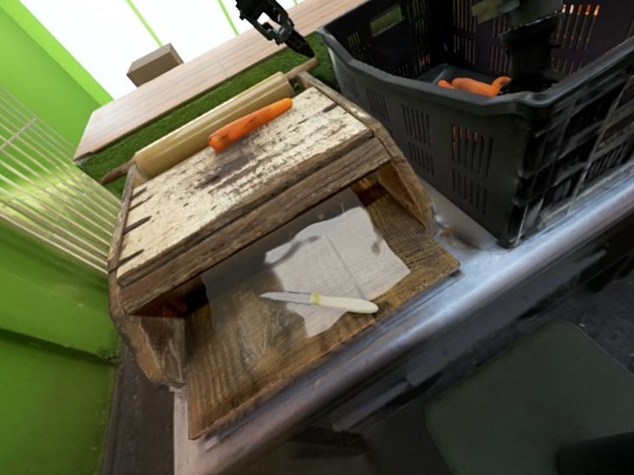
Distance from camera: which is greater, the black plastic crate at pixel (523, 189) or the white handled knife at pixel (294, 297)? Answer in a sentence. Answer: Seen from the camera, of the black plastic crate at pixel (523, 189) and the white handled knife at pixel (294, 297) the further one is the white handled knife.
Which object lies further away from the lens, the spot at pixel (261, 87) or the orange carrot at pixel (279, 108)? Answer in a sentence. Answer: Of the spot at pixel (261, 87) and the orange carrot at pixel (279, 108), the one farther from the camera is the spot at pixel (261, 87).
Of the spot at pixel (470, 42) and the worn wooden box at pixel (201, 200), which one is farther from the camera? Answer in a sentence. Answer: Comparing the spot at pixel (470, 42) and the worn wooden box at pixel (201, 200), the more distant object is the spot at pixel (470, 42).
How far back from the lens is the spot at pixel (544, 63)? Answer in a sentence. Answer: The range from the camera to the spot at pixel (544, 63) is 33.5 centimetres.
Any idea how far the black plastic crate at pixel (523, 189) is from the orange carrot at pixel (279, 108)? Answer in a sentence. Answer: The black plastic crate at pixel (523, 189) and the orange carrot at pixel (279, 108) are 44.9 centimetres apart.
